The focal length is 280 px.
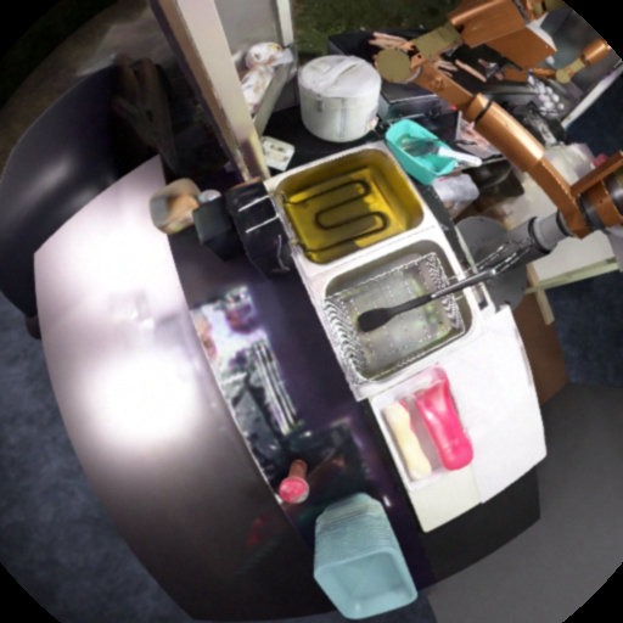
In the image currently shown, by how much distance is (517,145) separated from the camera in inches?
11.31

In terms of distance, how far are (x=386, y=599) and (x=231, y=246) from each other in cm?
97.2

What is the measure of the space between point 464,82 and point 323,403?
3.891 feet

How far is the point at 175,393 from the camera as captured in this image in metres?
0.724

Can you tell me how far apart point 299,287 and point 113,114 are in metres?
1.710

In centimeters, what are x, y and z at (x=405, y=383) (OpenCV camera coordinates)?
(22.5, 17.3, 61.6)

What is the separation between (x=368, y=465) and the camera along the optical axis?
2.147 feet

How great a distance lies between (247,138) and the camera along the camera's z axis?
18.49 inches

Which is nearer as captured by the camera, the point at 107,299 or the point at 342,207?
the point at 342,207

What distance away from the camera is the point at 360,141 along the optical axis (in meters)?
0.750

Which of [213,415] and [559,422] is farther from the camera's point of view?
[559,422]

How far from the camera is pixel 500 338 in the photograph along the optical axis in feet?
2.100

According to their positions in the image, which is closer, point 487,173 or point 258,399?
point 258,399

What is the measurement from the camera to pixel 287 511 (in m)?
0.647

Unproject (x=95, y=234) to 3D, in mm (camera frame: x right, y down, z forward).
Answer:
(-822, -294, 795)

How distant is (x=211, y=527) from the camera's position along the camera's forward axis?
67.4cm

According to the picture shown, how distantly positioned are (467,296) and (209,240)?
60.3cm
